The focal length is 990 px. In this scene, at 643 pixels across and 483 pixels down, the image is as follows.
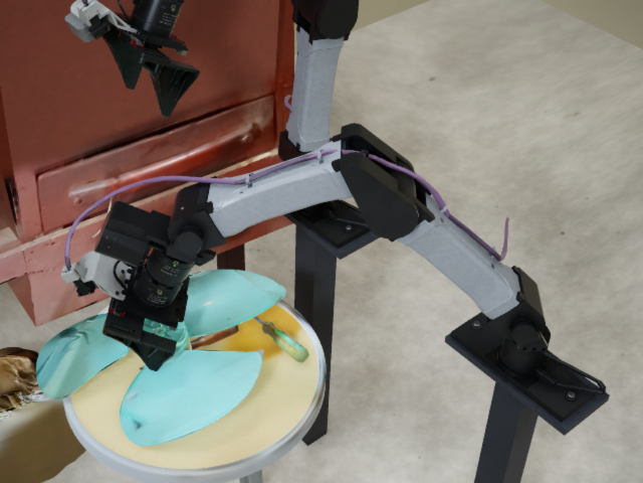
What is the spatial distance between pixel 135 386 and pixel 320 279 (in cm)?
46.7

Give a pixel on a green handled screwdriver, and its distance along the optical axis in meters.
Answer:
(275, 333), 1.483 meters

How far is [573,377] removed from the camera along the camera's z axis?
139.0cm

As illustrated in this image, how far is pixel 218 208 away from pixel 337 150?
0.532 ft

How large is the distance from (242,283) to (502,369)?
0.41m

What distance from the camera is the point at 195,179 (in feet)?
4.10

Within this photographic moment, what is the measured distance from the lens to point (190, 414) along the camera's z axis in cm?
133.5

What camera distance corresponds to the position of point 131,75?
138.4cm

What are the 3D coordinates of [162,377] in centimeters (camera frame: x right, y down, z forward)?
(-22.4, 19.1, 138.5)

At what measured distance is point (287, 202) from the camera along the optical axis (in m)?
1.21

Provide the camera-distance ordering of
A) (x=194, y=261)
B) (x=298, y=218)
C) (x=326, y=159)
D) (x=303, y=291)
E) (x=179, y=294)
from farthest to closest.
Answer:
(x=303, y=291)
(x=298, y=218)
(x=179, y=294)
(x=194, y=261)
(x=326, y=159)

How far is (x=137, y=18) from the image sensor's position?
1.28m

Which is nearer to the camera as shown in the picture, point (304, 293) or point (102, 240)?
point (102, 240)

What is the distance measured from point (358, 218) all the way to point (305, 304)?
23.3 cm

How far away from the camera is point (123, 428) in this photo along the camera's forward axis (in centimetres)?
135.9

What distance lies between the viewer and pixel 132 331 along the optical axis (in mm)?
1316

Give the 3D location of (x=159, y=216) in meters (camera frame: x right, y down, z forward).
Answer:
(-0.210, -0.032, 1.275)

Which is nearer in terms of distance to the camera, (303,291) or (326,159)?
(326,159)
